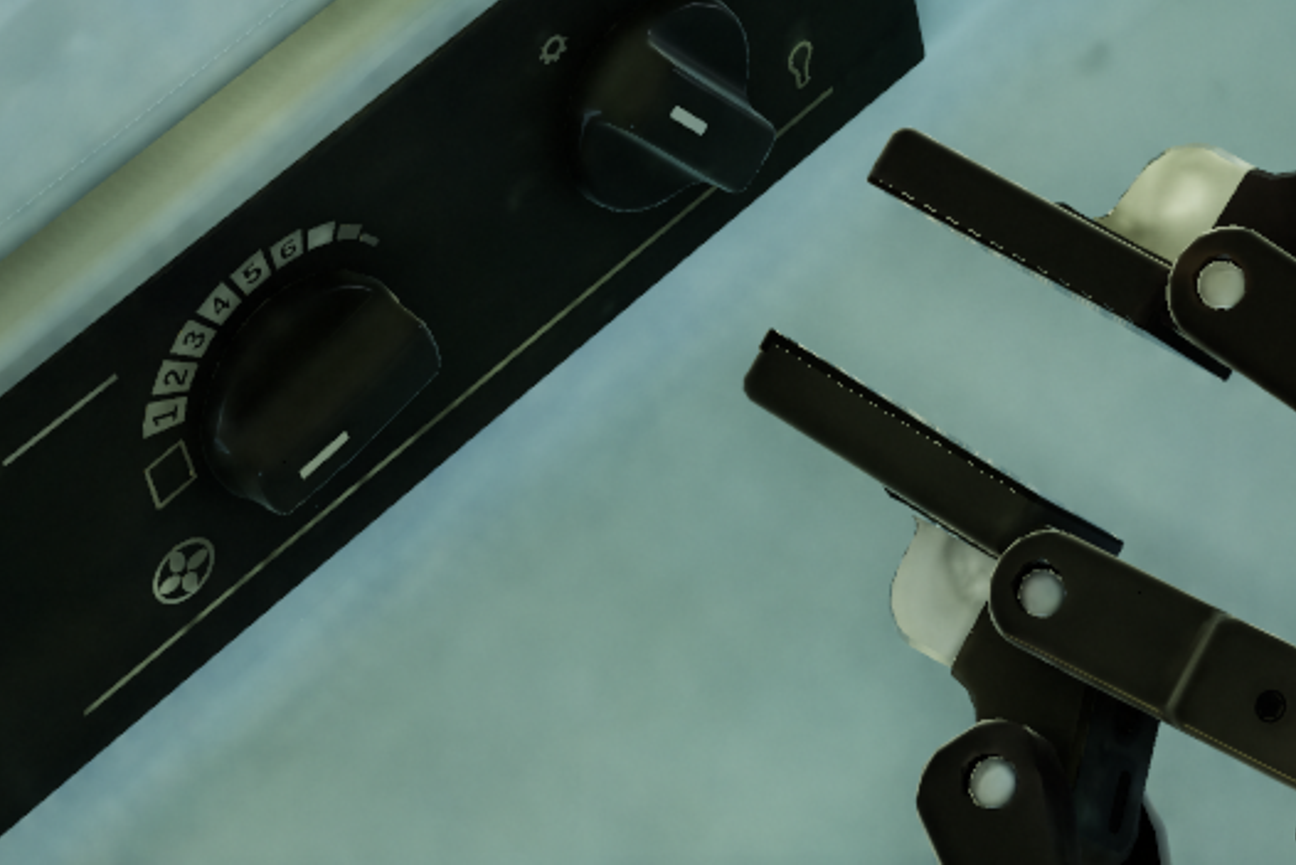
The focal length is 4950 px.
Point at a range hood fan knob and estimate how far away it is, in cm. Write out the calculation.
Pixel: (284, 405)
Endpoints: (214, 474), (394, 294)
Span in the image = √((394 - 214)² + (474 - 294)²) = 255 px
True span ≈ 2.6 cm
Depth = focal length × true span / span in the image = 4950 × 2.6 / 255 = 50.5 cm
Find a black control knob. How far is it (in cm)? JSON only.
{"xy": [641, 126], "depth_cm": 51.3}
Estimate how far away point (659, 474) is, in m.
0.546
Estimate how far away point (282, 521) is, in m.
0.515
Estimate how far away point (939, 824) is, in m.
0.469
